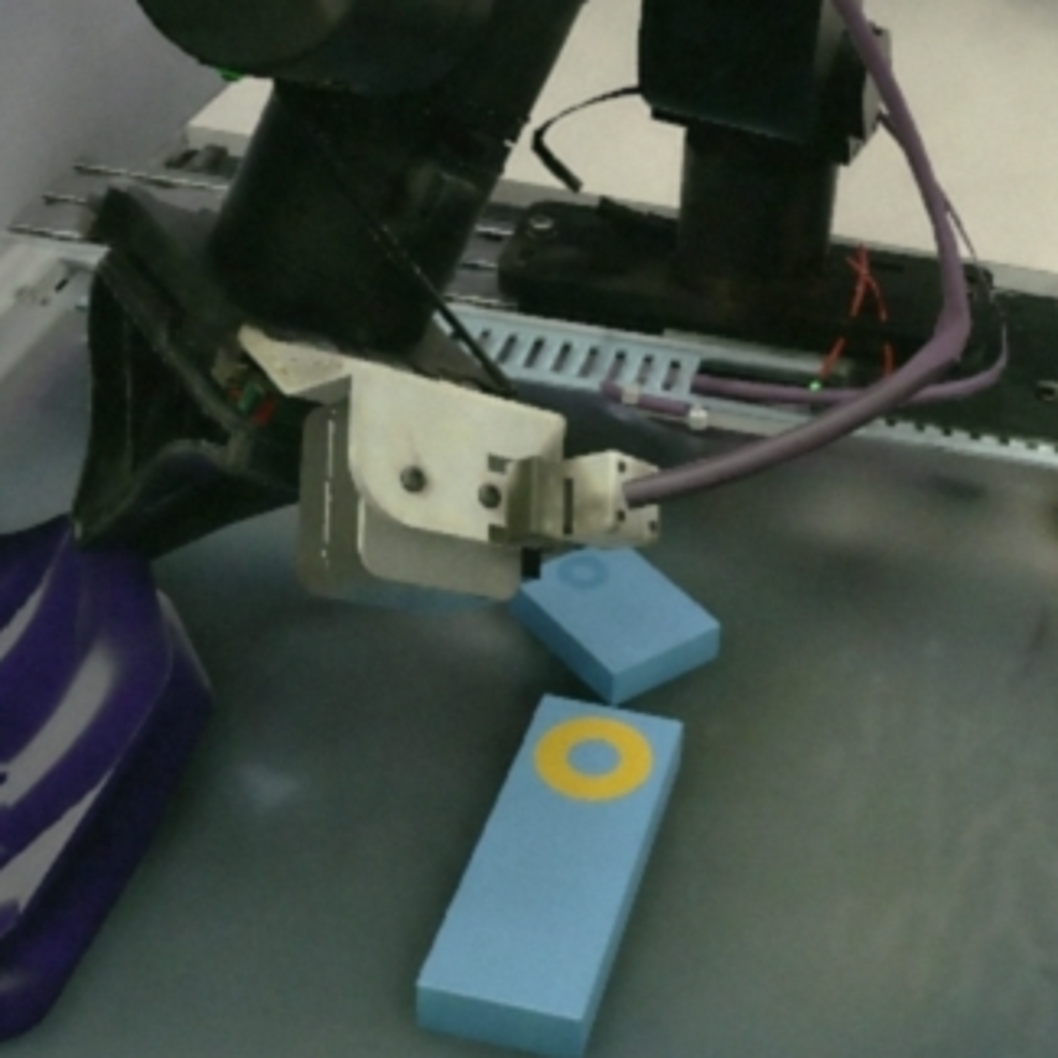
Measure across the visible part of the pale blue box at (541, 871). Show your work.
Actual size ≈ 4.4 cm
Opposite edges: (475, 849), (631, 901)
Size in pixels = √((631 - 475)² + (901 - 849)²) = 164 px
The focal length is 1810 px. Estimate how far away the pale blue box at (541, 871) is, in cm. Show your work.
Depth = focal length · actual size / size in pixels = 1810 · 4.4 / 164 = 48.6 cm
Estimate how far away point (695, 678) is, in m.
0.566
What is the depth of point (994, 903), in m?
0.504
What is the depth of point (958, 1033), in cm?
46.7
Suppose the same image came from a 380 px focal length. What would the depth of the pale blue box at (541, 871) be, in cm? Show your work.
Depth = focal length · actual size / size in pixels = 380 · 4.4 / 164 = 10.2 cm
